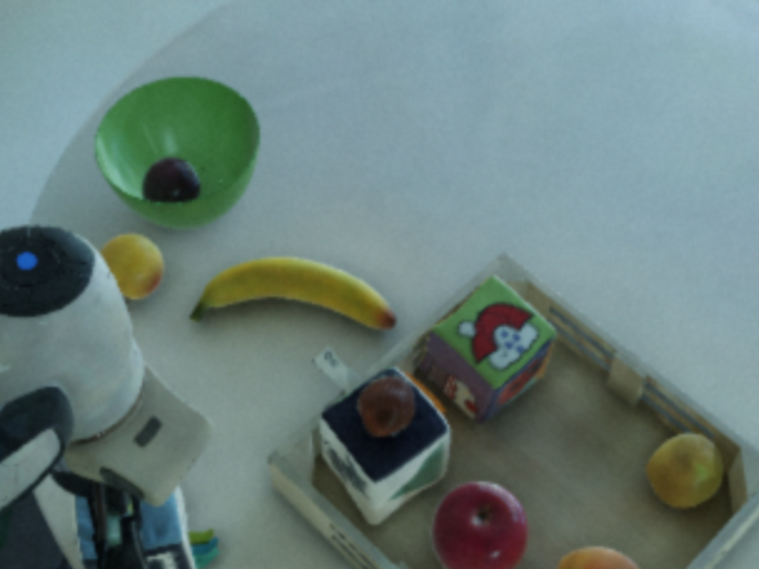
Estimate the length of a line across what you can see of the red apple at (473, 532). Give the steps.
Actual size ≈ 7.4 cm
Opposite edges: (431, 532), (529, 532)
Apparent size = 529 - 431 = 98 px
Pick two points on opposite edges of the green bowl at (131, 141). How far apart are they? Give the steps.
Actual size ≈ 15.0 cm
Opposite edges: (95, 153), (256, 153)
Apparent size = 256 - 95 = 161 px
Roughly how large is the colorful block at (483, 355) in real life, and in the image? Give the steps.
Actual size ≈ 10.7 cm
Opposite edges: (445, 394), (531, 308)
Apparent size = √((531 - 445)² + (394 - 308)²) = 122 px
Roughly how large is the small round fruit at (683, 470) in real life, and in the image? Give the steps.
Actual size ≈ 5.8 cm
Opposite edges: (646, 470), (720, 470)
Apparent size = 720 - 646 = 74 px
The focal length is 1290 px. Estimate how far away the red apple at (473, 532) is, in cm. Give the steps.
Depth = focal length × actual size / apparent size = 1290 × 7.4 / 98 = 97.4 cm
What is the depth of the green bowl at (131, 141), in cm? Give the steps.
Depth = focal length × actual size / apparent size = 1290 × 15.0 / 161 = 120.2 cm
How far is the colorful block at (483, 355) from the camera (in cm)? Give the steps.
Depth = focal length × actual size / apparent size = 1290 × 10.7 / 122 = 113.1 cm
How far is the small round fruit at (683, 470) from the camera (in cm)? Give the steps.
Depth = focal length × actual size / apparent size = 1290 × 5.8 / 74 = 101.1 cm
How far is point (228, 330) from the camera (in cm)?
116.6
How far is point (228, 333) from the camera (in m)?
1.164
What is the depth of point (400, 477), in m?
0.995
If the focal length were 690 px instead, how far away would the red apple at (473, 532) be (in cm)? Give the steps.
Depth = focal length × actual size / apparent size = 690 × 7.4 / 98 = 52.1 cm
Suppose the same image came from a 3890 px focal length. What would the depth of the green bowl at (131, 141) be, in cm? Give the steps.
Depth = focal length × actual size / apparent size = 3890 × 15.0 / 161 = 362.4 cm
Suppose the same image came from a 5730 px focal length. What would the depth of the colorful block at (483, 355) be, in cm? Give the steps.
Depth = focal length × actual size / apparent size = 5730 × 10.7 / 122 = 502.5 cm
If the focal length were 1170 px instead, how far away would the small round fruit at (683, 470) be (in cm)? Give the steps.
Depth = focal length × actual size / apparent size = 1170 × 5.8 / 74 = 91.7 cm
